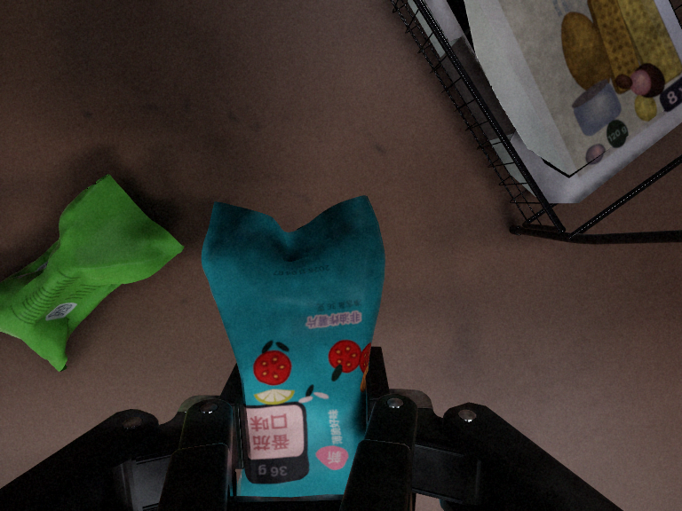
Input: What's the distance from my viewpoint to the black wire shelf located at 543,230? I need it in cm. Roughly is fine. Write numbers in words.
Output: Twenty-three centimetres
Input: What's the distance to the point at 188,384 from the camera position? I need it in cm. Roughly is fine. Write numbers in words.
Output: Twenty-seven centimetres
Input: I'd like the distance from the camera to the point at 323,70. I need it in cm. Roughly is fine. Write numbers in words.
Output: Twenty-five centimetres
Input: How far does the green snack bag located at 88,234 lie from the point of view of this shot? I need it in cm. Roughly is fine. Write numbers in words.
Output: Twenty-two centimetres
